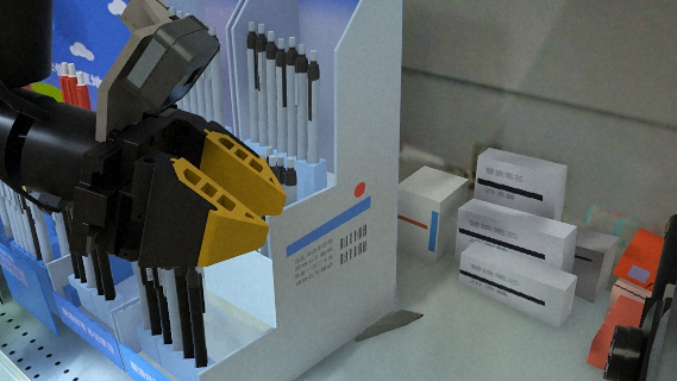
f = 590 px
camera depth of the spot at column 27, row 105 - 12.4 inches
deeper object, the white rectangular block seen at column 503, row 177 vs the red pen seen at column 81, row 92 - the white rectangular block
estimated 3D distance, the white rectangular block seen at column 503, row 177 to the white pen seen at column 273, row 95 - 12.1 inches
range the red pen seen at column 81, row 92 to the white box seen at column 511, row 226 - 18.9 inches
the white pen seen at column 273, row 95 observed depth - 21.8 inches
